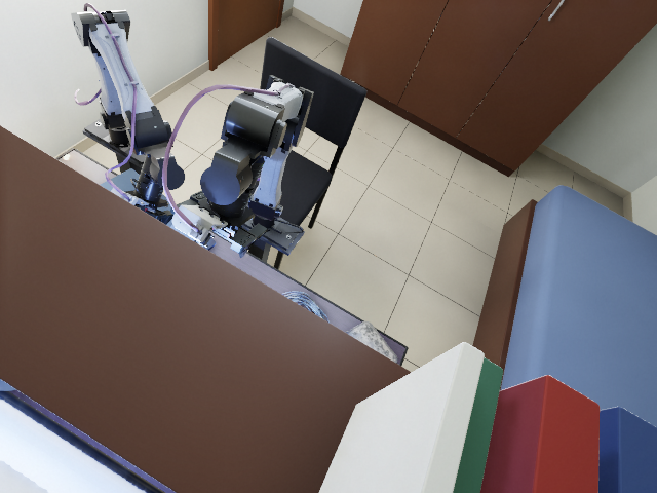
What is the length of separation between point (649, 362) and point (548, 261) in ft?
1.814

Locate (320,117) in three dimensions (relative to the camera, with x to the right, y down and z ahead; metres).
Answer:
(-0.031, -0.513, 1.495)

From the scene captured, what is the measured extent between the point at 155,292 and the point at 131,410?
4.84 inches

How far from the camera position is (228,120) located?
1.787ft

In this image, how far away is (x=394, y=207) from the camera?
2.359 m

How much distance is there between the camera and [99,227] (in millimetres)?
444

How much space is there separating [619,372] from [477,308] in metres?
0.703

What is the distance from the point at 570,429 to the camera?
0.198 m

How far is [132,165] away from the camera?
3.940 ft

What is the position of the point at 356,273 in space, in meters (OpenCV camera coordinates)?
(0.152, 0.147, 2.024)

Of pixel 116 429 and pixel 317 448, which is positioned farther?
pixel 317 448

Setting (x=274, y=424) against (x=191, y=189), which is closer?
(x=274, y=424)

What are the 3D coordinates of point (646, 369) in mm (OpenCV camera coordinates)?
(1314, 507, 1554)

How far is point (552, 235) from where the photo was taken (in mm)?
1869

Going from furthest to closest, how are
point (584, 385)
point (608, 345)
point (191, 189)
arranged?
point (191, 189), point (608, 345), point (584, 385)

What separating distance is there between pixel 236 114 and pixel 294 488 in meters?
0.468

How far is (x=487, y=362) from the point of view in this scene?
253 mm

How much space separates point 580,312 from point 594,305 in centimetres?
10.8

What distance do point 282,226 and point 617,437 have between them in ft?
3.176

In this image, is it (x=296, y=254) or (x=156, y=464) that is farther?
(x=296, y=254)

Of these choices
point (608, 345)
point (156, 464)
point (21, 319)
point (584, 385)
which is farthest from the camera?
point (608, 345)

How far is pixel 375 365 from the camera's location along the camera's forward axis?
1.452ft

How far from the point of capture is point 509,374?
5.018ft
